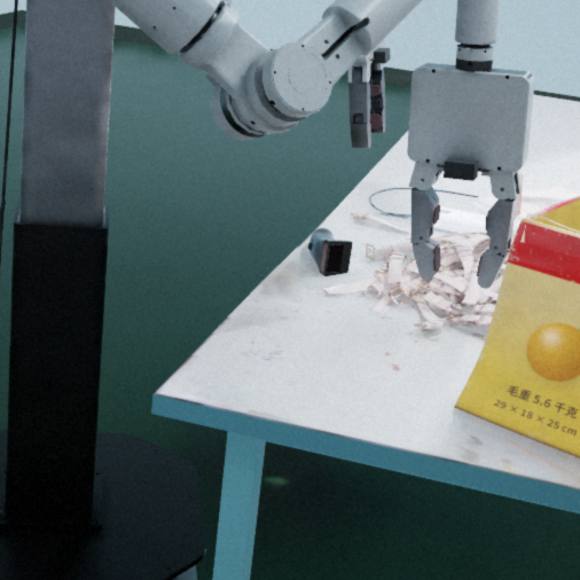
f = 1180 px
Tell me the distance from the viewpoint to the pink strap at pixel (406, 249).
1.93 m.
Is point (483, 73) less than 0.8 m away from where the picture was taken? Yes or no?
no
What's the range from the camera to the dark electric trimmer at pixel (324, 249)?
The camera is 1.82 m from the dark electric trimmer at pixel (324, 249).
